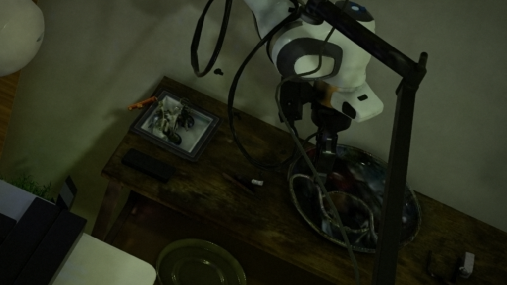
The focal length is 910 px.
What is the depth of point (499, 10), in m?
1.663
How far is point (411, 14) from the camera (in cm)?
171.0
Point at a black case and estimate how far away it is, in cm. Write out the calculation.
Pixel: (133, 160)
Endpoints: (124, 154), (172, 176)
Size in the image = √((172 − 124)² + (176 − 154)²) = 53 px
Actual size ≈ 9.6 cm
Depth = focal length × actual size / size in the image = 910 × 9.6 / 53 = 164.8 cm
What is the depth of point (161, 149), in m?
1.743
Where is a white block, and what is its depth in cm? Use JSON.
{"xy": [465, 265], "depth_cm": 176.4}
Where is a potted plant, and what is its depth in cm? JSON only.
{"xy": [38, 191], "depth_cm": 203.7}
